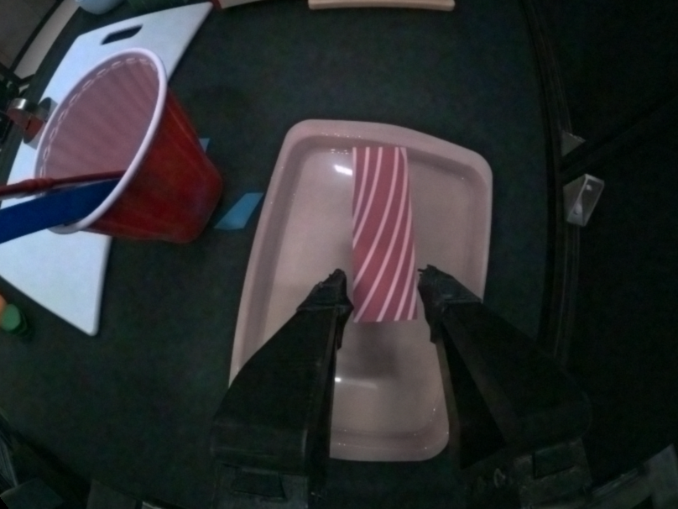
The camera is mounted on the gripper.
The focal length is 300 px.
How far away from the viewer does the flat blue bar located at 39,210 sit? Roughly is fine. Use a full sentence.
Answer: Measured from the camera, the flat blue bar located at 39,210 is 7 centimetres away.
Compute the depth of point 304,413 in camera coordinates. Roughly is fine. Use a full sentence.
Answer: The range from the camera to point 304,413 is 5 centimetres.
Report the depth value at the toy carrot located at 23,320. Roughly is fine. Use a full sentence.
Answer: From where the picture was taken, the toy carrot located at 23,320 is about 19 centimetres away.
